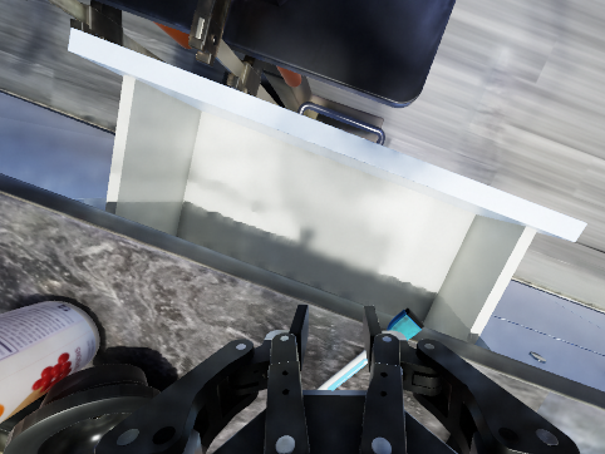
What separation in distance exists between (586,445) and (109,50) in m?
0.55

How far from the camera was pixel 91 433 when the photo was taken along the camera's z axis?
0.748 feet

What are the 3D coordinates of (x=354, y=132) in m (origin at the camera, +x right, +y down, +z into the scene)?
(0.198, -0.320, 0.911)

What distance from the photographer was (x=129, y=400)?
20.8 centimetres

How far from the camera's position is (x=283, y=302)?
0.22 meters

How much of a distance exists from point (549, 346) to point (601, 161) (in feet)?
3.29

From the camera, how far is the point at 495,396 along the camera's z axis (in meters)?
0.07

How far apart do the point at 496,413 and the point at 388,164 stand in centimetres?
19.7

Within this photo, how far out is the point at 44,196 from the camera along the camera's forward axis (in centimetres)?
27.9

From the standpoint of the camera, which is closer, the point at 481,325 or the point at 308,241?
the point at 481,325

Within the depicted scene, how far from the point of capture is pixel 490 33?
869 millimetres

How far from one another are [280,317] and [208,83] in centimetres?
21.7

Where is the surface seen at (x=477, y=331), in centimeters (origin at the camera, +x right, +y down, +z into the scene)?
(20.0, 11.9, 25.5)

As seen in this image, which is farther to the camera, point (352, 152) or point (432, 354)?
point (352, 152)

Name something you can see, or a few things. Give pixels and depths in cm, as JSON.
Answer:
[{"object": "blue marker", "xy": [339, 378], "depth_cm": 21.0}]

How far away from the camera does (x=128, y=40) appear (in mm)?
428

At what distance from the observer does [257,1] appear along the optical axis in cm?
28.7
